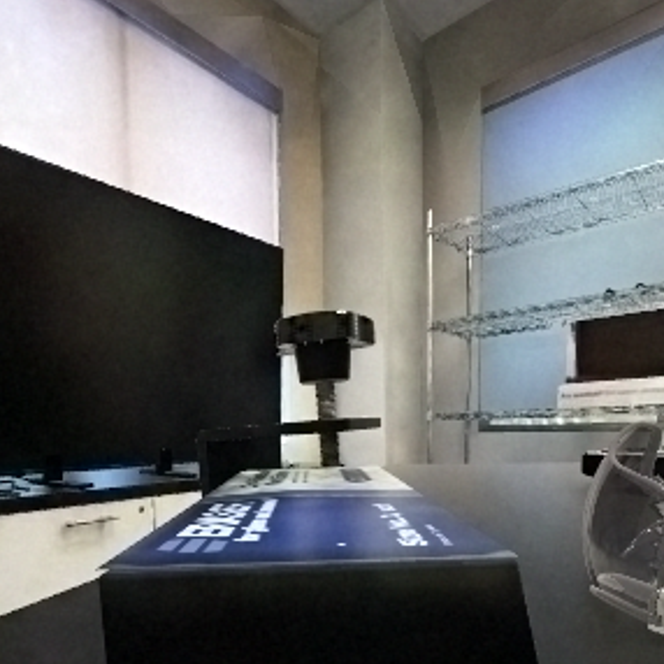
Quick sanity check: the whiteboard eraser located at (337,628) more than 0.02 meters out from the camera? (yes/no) yes
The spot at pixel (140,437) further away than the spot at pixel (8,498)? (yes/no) yes
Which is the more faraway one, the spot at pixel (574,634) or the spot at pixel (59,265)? the spot at pixel (59,265)
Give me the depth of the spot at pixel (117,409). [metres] 1.51 meters
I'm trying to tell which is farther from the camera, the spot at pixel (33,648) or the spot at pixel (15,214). the spot at pixel (15,214)
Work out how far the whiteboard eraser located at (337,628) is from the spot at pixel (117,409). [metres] 1.63 meters
